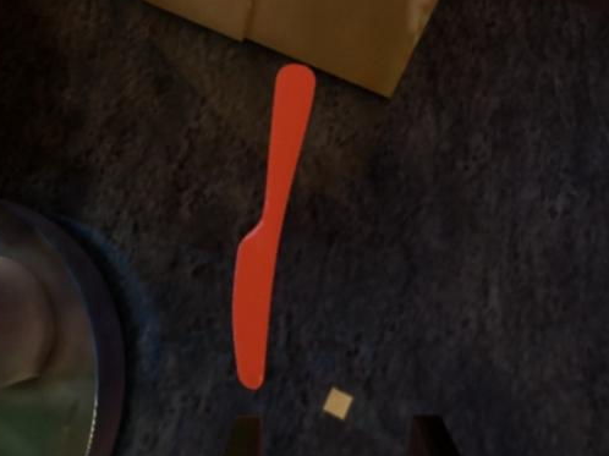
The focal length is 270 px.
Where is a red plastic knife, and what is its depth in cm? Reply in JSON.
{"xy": [257, 301], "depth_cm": 13.8}
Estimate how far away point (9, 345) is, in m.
0.098
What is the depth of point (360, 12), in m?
0.114
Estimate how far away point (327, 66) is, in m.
0.150
